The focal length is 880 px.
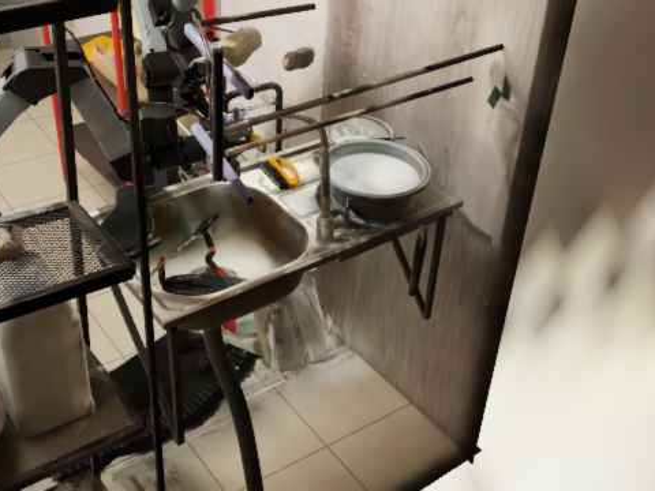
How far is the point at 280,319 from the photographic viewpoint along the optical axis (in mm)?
2413

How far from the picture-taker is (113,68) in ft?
8.727

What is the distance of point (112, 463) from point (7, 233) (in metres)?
1.104

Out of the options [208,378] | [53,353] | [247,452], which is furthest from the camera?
[208,378]

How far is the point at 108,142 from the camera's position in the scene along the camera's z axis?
65.91 inches

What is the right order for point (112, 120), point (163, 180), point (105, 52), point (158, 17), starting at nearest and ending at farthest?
point (112, 120) < point (158, 17) < point (163, 180) < point (105, 52)

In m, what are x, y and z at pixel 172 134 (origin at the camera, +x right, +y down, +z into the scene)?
(-0.298, -0.214, 1.711)

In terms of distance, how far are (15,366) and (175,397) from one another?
339 millimetres

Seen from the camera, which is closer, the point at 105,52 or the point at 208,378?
the point at 208,378

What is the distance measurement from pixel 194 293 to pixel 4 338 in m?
0.442

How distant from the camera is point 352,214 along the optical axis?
181.6cm

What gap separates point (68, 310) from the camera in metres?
1.405

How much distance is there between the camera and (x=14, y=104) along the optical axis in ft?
5.158

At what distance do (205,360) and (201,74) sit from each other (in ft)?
3.251

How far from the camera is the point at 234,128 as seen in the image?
57.02 inches

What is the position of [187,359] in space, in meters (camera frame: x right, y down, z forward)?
(-0.402, 0.328, 2.555)

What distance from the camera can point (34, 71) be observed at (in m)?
1.533

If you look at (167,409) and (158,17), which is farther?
(158,17)

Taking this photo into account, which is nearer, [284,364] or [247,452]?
[247,452]

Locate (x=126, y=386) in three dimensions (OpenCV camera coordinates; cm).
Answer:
(-55.6, 39.0, 245.8)

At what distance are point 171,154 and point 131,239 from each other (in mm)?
186

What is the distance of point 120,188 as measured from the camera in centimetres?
181.8

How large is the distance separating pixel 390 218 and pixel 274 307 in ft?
2.181
